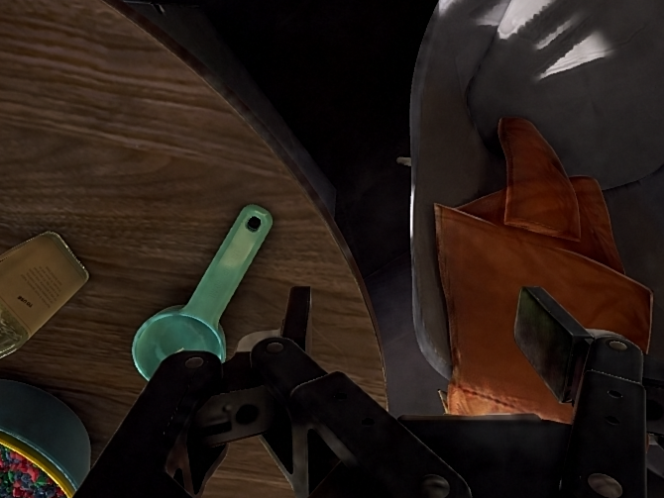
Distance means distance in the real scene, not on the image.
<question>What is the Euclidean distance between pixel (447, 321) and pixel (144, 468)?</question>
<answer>My estimate is 66.4 cm.</answer>
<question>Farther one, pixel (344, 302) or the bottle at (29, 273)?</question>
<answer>Pixel (344, 302), it's more distant.</answer>
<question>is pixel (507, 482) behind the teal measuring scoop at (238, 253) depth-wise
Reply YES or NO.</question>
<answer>NO.</answer>
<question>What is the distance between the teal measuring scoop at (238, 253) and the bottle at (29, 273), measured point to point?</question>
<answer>Looks like 12.5 cm.</answer>
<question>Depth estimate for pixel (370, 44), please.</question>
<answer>Maybe 121.2 cm.</answer>
